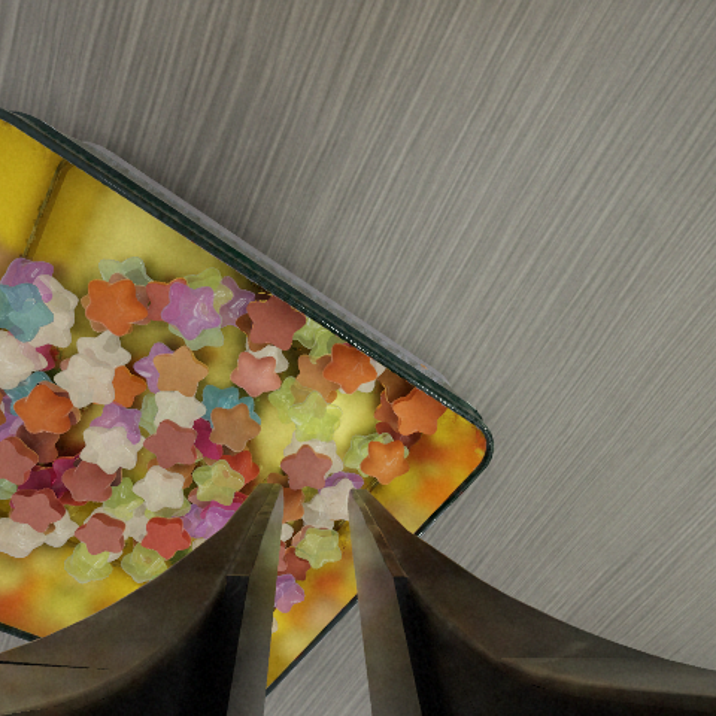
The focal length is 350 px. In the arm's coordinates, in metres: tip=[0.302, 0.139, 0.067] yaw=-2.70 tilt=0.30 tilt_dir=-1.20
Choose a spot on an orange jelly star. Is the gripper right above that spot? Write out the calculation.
Orange jelly star: at (376, 463)
Going straight down, the gripper lands at: (313, 436)
Offset right in the image ≈ 0.025 m
Offset up in the image ≈ -0.006 m
Image right, in the arm's axes = (cos(yaw), sin(yaw)) = (cos(-2.70), sin(-2.70)) = (-0.904, -0.427)
Image up, in the arm's axes = (-sin(yaw), cos(yaw)) = (0.427, -0.904)
Move = offset right × image right + offset up × image up = 0.025 × (-0.904, -0.427) + (-0.006) × (0.427, -0.904) = (-0.025, -0.005) m
New position = tip + move = (0.302, 0.139) + (-0.025, -0.005) = (0.277, 0.134) m
Length of the move = √((-0.025)² + (-0.005)²) = 0.025 m
Lined up (within 0.02 m)? 0.025 ≥ 0.02, so no
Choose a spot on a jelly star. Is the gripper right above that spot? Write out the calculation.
Jelly star: at (311, 470)
Going straight down, the gripper lands at: (313, 436)
Offset right in the image ≈ -0.001 m
Offset up in the image ≈ -0.009 m
Image right, in the arm's axes = (cos(yaw), sin(yaw)) = (cos(-2.70), sin(-2.70)) = (-0.904, -0.427)
Image up, in the arm's axes = (-sin(yaw), cos(yaw)) = (0.427, -0.904)
Move = offset right × image right + offset up × image up = -0.001 × (-0.904, -0.427) + (-0.009) × (0.427, -0.904) = (-0.003, 0.009) m
New position = tip + move = (0.302, 0.139) + (-0.003, 0.009) = (0.299, 0.148) m
Length of the move = √((-0.003)² + 0.009²) = 0.009 m
Lined up (within 0.02 m)? 0.009 < 0.02, so yes
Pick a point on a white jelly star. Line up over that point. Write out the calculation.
White jelly star: at (79, 381)
Going straight down, the gripper lands at: (313, 436)
Offset right in the image ≈ -0.083 m
Offset up in the image ≈ 0.029 m
Image right, in the arm's axes = (cos(yaw), sin(yaw)) = (cos(-2.70), sin(-2.70)) = (-0.904, -0.427)
Image up, in the arm's axes = (-sin(yaw), cos(yaw)) = (0.427, -0.904)
Move = offset right × image right + offset up × image up = -0.083 × (-0.904, -0.427) + 0.029 × (0.427, -0.904) = (0.087, 0.009) m
New position = tip + move = (0.302, 0.139) + (0.087, 0.009) = (0.389, 0.148) m
Length of the move = √(0.087² + 0.009²) = 0.087 m
Lined up already (within 0.02 m)? 0.087 ≥ 0.02, so no
